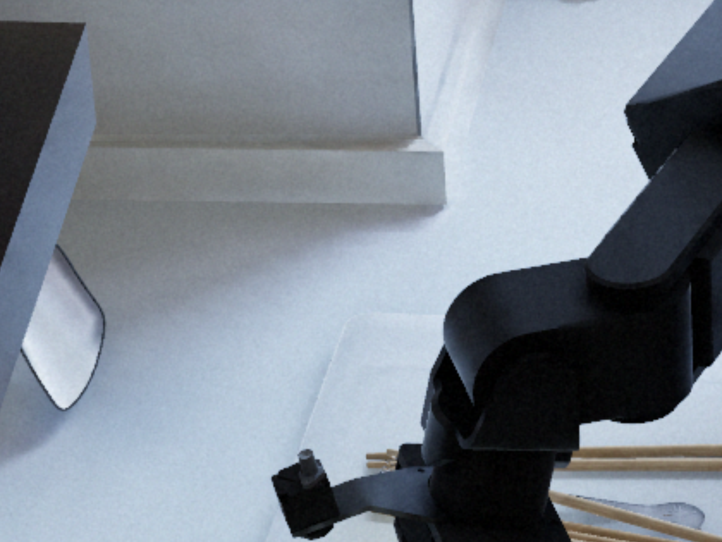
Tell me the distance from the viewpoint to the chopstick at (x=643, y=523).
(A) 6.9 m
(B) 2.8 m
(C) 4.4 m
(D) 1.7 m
B

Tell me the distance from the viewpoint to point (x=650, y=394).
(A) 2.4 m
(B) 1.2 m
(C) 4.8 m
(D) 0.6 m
A

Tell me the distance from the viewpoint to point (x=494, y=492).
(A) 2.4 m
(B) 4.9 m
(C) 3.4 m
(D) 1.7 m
A

